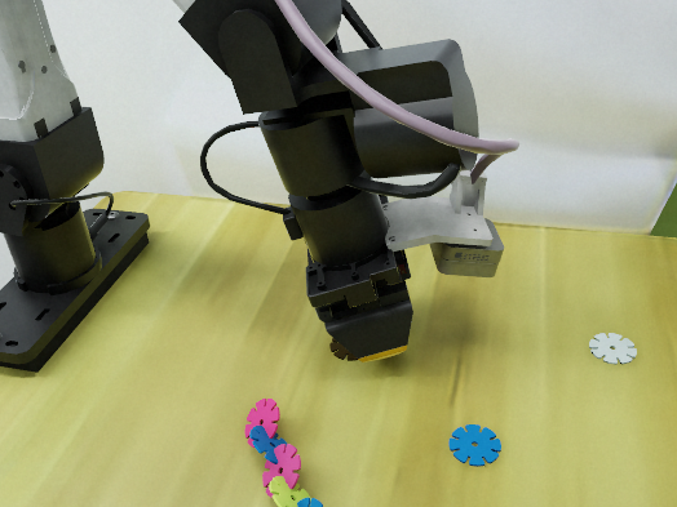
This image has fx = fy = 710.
direct distance the pink snowflake block at (293, 465)–the blue snowflake block at (482, 437): 125 millimeters
distance from point (651, 281) to point (416, 316): 200 millimeters
the blue snowflake block at (482, 437) distance from viewpoint: 460 millimeters
distant one of point (416, 316), the pink snowflake block at (293, 465): Point (416, 316)
which nearer point (115, 448) vs point (651, 281): Point (115, 448)
point (26, 328) camera distance: 540 millimeters
camera depth of point (541, 293): 582 millimeters
